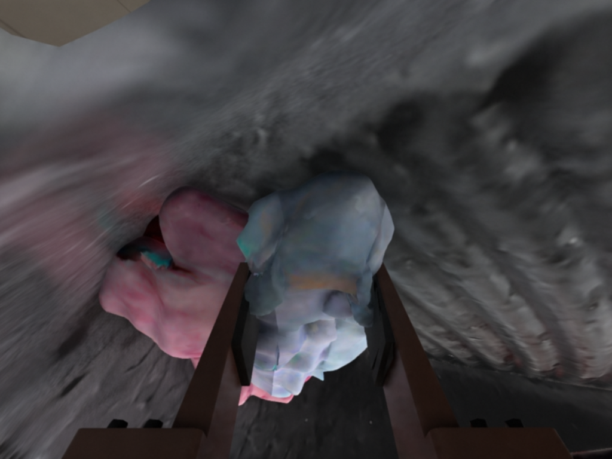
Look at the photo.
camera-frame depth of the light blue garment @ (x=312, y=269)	3.8 inches
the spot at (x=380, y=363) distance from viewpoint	3.6 inches
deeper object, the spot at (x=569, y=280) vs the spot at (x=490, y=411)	the spot at (x=490, y=411)
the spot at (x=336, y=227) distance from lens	3.3 inches
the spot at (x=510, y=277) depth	4.6 inches
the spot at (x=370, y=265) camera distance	3.8 inches
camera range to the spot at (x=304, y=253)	3.7 inches
